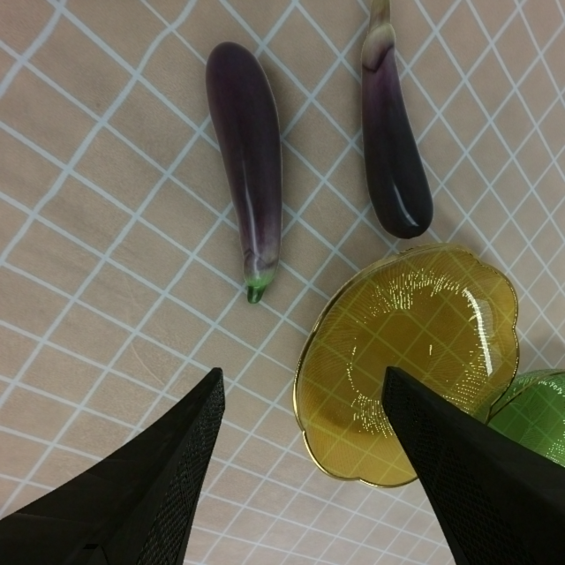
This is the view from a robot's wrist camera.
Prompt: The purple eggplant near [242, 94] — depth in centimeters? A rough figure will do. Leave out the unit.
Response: 12

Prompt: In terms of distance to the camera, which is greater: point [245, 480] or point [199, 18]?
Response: point [245, 480]

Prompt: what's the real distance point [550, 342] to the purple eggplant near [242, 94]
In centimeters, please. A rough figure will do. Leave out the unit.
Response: 48

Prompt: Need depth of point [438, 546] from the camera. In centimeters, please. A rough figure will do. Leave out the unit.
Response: 33

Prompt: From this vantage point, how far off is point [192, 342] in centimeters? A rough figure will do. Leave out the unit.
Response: 19

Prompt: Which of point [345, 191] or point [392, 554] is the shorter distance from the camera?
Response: point [345, 191]

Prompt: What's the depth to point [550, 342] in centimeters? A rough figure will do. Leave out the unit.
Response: 30

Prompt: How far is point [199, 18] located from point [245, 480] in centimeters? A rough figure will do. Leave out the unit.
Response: 40

